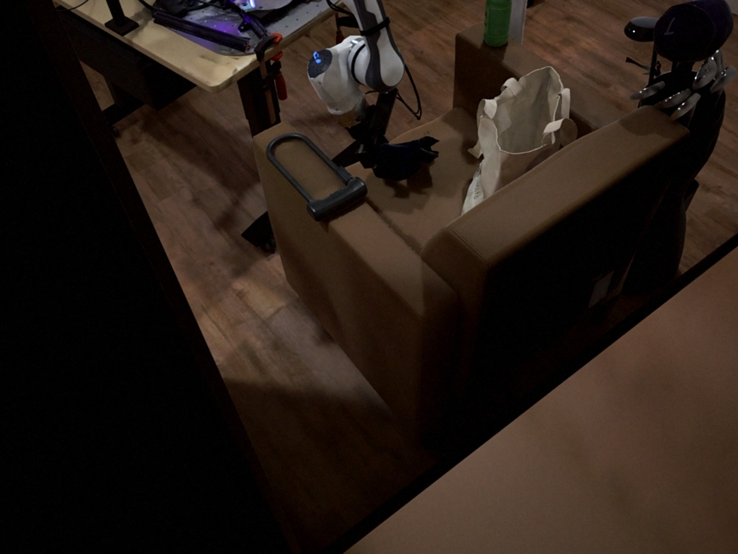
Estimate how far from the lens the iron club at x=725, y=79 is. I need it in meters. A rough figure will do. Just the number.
1.4
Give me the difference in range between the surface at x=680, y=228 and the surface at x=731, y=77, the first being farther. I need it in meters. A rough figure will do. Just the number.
0.6
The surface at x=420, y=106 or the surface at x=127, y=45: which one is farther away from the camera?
surface at x=127, y=45
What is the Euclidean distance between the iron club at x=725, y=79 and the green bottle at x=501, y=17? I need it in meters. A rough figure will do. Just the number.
0.6
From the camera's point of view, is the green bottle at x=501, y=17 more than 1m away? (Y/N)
Y
